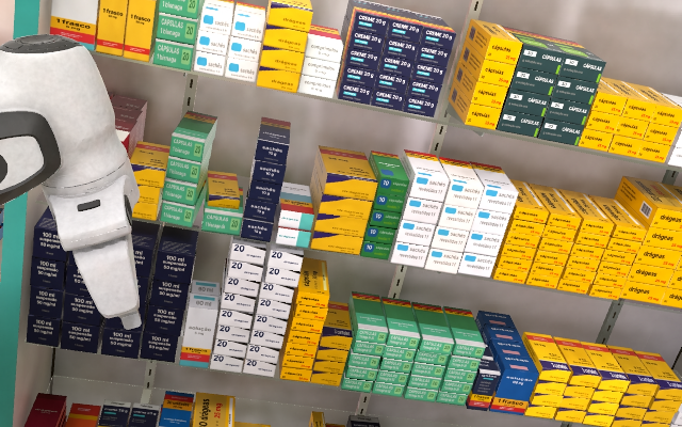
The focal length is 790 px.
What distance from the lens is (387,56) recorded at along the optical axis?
3.772 ft

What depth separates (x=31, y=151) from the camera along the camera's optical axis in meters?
0.690

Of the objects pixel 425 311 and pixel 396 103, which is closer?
pixel 396 103

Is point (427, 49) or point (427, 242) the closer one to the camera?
point (427, 49)

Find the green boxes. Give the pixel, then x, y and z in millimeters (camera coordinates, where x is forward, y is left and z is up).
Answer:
(178, 206), at (1221, 253, 11)

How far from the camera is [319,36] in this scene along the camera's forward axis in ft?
3.774

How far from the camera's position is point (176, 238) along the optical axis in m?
1.277

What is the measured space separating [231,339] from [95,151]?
639 mm

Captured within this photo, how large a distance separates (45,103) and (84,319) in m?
0.654

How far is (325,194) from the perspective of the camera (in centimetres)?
122.7

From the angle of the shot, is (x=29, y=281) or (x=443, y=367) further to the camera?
(x=443, y=367)

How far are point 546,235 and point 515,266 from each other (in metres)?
0.073

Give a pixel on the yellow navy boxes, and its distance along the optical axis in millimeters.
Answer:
(339, 211), 1242 millimeters

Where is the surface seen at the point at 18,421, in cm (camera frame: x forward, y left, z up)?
(138.5, 56.8, -36.5)

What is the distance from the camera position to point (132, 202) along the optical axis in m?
0.776

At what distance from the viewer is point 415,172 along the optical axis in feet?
4.033

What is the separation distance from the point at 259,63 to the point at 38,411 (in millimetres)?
773

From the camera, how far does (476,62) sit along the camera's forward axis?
1.194 meters

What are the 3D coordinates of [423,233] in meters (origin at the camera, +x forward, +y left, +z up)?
(1.266, -0.133, -0.032)

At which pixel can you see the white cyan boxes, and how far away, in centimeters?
(241,56), 112.6 centimeters
